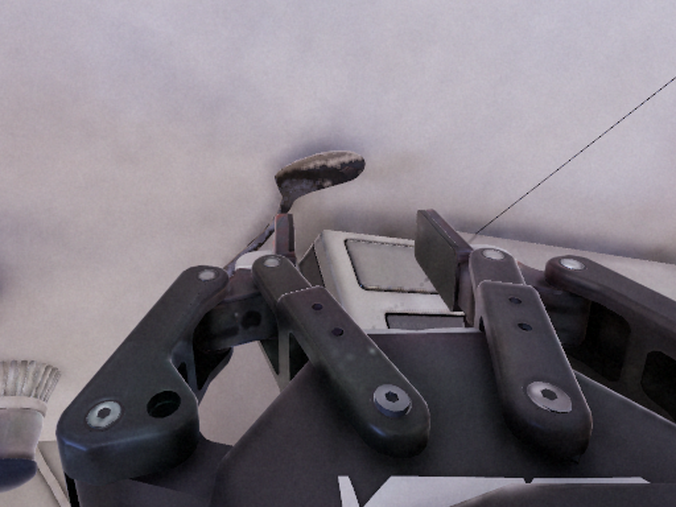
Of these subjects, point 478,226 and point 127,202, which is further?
point 478,226

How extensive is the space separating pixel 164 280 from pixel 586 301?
22.8 centimetres

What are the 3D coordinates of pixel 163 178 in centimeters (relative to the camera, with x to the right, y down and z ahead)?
(-8.8, -3.8, 19.0)

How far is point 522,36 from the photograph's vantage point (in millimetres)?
179

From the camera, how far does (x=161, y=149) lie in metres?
0.17

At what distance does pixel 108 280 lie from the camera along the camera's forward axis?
25.2cm

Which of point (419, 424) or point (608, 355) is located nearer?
point (419, 424)

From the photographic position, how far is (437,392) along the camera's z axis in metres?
0.09

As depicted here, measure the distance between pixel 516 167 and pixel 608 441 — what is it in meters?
0.21

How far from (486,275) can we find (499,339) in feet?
0.10

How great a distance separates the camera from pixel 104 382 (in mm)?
80

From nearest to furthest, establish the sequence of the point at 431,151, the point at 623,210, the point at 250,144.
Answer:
the point at 250,144, the point at 431,151, the point at 623,210

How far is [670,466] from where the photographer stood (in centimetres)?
8.1

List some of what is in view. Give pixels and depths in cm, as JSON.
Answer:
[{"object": "spoon", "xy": [305, 177], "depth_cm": 21.6}, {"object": "dish brush", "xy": [13, 421], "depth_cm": 30.3}]

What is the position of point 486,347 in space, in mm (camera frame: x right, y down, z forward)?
(28, 17, 101)

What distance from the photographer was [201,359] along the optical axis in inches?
4.73

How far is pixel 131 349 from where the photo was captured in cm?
8.8
